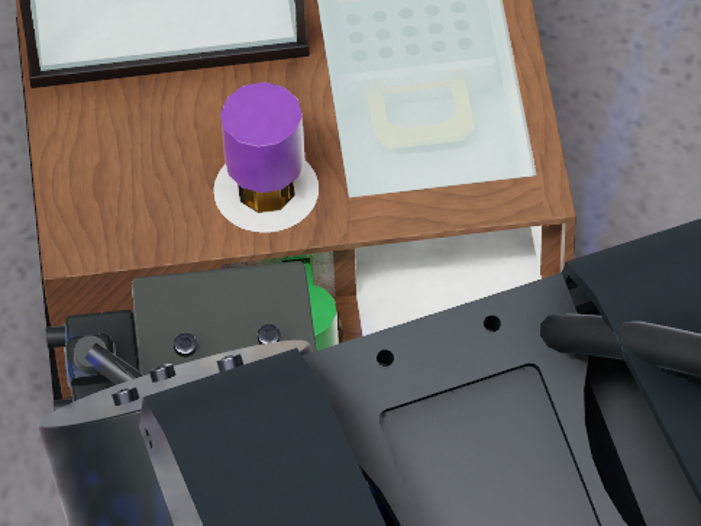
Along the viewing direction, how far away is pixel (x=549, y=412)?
19.7 inches

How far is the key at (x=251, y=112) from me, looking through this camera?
39.5 inches

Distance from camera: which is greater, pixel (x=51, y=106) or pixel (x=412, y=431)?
pixel (x=51, y=106)

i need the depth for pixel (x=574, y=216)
40.3 inches

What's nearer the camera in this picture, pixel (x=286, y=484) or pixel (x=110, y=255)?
pixel (x=286, y=484)

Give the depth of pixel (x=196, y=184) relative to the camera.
40.7 inches

